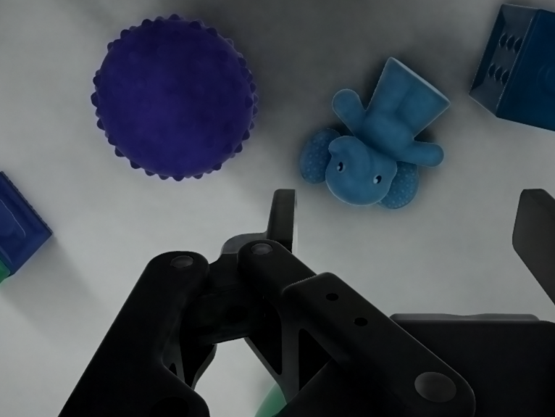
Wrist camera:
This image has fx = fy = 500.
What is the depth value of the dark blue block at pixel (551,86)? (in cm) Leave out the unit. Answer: 24.9
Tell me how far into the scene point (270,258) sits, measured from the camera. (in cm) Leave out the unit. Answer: 11.6
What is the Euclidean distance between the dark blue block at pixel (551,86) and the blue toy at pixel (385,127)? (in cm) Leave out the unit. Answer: 8.7
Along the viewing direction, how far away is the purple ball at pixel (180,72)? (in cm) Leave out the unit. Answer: 23.3
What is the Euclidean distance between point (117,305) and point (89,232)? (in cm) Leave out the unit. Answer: 6.3
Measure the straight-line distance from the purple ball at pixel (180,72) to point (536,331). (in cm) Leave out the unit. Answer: 18.9
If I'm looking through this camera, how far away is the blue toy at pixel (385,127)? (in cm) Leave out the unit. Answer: 28.7
